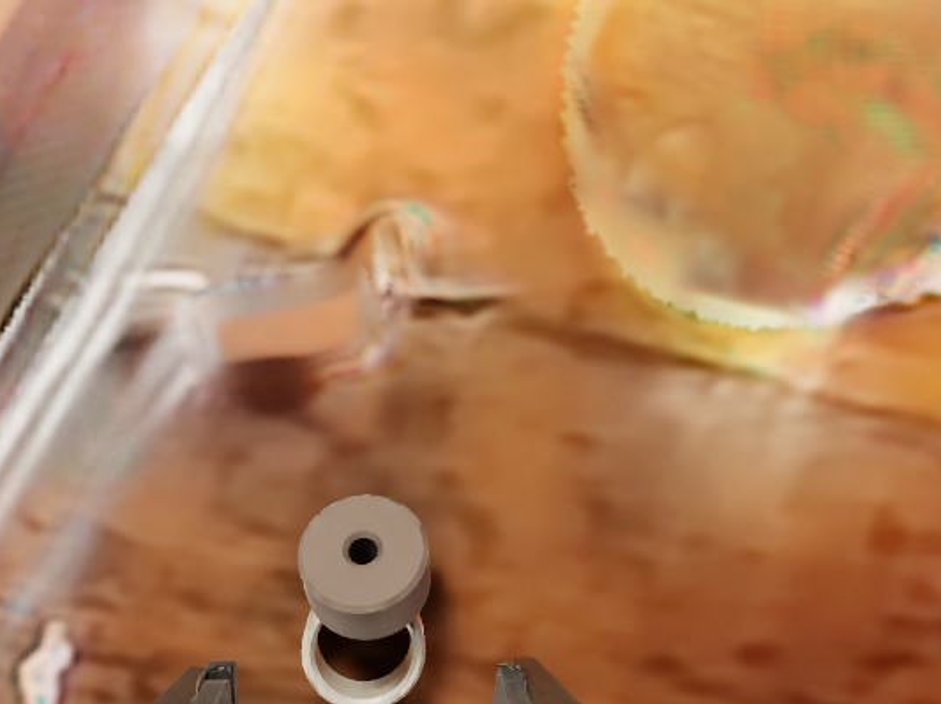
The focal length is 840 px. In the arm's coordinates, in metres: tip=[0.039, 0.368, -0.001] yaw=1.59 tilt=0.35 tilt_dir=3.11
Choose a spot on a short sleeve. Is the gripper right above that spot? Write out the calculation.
Short sleeve: pixel (389, 692)
Spot straight below the gripper: (364, 607)
Error right in the image ≈ 0.004 m
Error up in the image ≈ -0.010 m
Image right, in the arm's axes = (cos(yaw), sin(yaw)) = (cos(1.59), sin(1.59)) = (-0.019, 1.000)
Image up, in the arm's axes = (-sin(yaw), cos(yaw)) = (-1.000, -0.019)
Move = error right · image right + error up · image up = 0.004 · (-0.019, 1.000) + (-0.010) · (-1.000, -0.019) = (0.010, 0.004) m
Goal = tip + move = (0.039, 0.368) + (0.010, 0.004) = (0.049, 0.372) m
Length of the move = √(0.010² + 0.004²) = 0.011 m
Lined up (within 0.02 m)? 0.011 < 0.02, so yes
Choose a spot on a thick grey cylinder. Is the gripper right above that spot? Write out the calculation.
Thick grey cylinder: pixel (350, 546)
Spot straight below the gripper: (364, 607)
Error right in the image ≈ -0.002 m
Error up in the image ≈ 0.013 m
Image right, in the arm's axes = (cos(yaw), sin(yaw)) = (cos(1.59), sin(1.59)) = (-0.019, 1.000)
Image up, in the arm's axes = (-sin(yaw), cos(yaw)) = (-1.000, -0.019)
Move = error right · image right + error up · image up = -0.002 · (-0.019, 1.000) + 0.013 · (-1.000, -0.019) = (-0.013, -0.002) m
Goal = tip + move = (0.039, 0.368) + (-0.013, -0.002) = (0.026, 0.366) m
Length of the move = √((-0.013)² + (-0.002)²) = 0.013 m
Lined up (within 0.02 m)? 0.013 < 0.02, so yes
